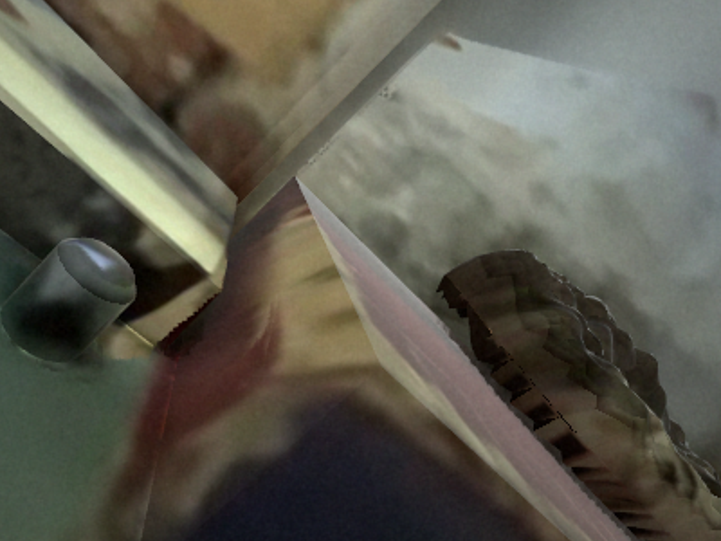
I need to know which is nearer the camera, the surface at 292,294 or the dark crumpled rag at 575,374. the surface at 292,294
Does the gap between the lens and the surface at 244,534 exceed 200 mm? Answer yes or no. no
Distance from camera to the surface at 348,531: does it exceed 200 mm? Answer yes or no. no
Need depth of the surface at 112,100 from the camera. about 220 mm
What is the true 3D distance from the surface at 561,370 to the dark crumpled rag at 575,374? about 6 mm
I'm checking: the surface at 464,509 further than 60 mm from the camera? Answer yes or no. yes
What's the spatial distance between the surface at 112,100 and the surface at 244,534? about 229 mm
